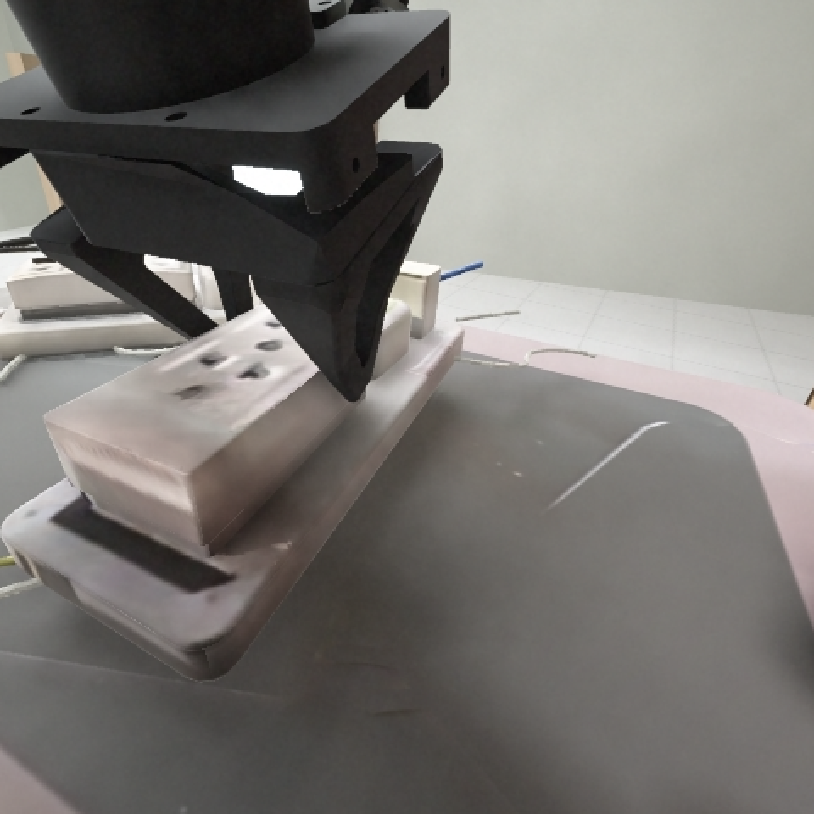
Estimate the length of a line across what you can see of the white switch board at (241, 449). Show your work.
Real span ≈ 7.6 cm
Edge pixels: (134, 369), (338, 522)
Span in pixels = √((338 - 134)² + (522 - 369)²) = 255 px
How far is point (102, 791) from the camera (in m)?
0.109
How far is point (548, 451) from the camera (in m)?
0.232
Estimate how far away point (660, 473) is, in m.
0.222
